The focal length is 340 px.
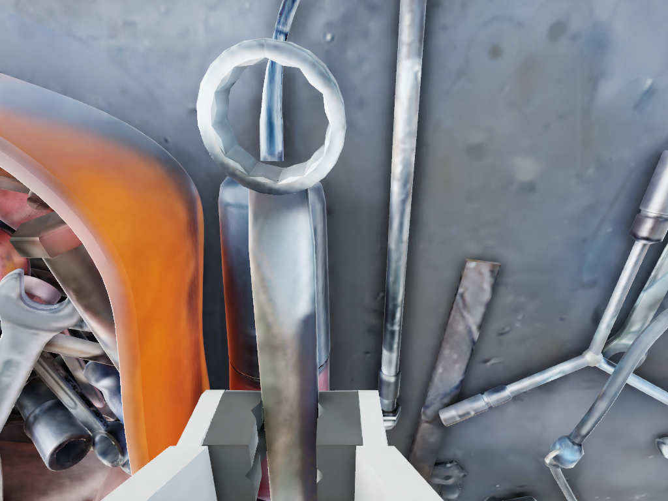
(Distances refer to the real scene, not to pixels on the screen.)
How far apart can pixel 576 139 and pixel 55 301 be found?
29.0 centimetres

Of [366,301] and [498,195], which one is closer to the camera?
[498,195]

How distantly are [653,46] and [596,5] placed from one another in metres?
0.038

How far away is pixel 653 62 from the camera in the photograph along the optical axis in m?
0.178

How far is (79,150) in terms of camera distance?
0.130m

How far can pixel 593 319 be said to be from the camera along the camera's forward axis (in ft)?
0.771

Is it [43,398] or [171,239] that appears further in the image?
[43,398]

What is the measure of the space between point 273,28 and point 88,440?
27.3cm

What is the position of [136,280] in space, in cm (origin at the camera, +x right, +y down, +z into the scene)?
(-7.4, 1.1, 12.7)

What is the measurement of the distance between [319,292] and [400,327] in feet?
0.244

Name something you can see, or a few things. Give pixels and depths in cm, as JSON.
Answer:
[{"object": "long steel rod", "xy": [407, 22], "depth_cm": 16.3}, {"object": "grey socket wrench", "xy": [655, 221], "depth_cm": 19.3}]

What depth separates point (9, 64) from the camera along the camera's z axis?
18.4 centimetres

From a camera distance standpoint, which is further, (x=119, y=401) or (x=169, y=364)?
(x=119, y=401)

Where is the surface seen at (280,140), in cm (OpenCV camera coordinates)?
(-2.8, -5.8, 17.9)

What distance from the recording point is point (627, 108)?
0.186m

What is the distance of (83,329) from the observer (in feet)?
0.602

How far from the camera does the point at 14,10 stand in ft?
0.572

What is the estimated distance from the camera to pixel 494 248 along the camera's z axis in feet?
0.714
